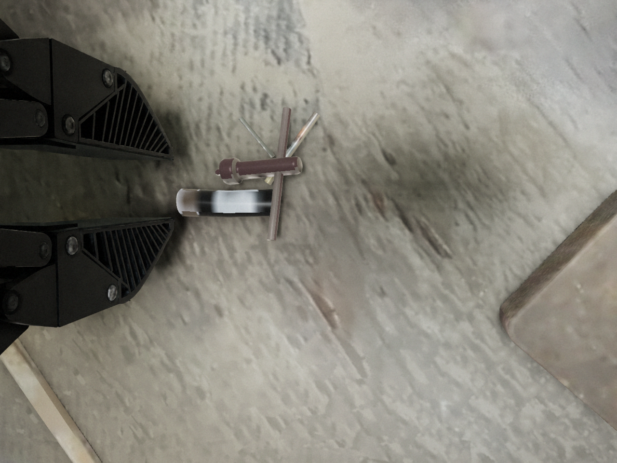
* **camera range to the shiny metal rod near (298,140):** 209 millimeters
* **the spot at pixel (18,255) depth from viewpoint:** 113 millimeters
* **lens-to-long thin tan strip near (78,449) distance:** 233 millimeters
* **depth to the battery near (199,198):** 209 millimeters
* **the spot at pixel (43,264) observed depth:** 122 millimeters
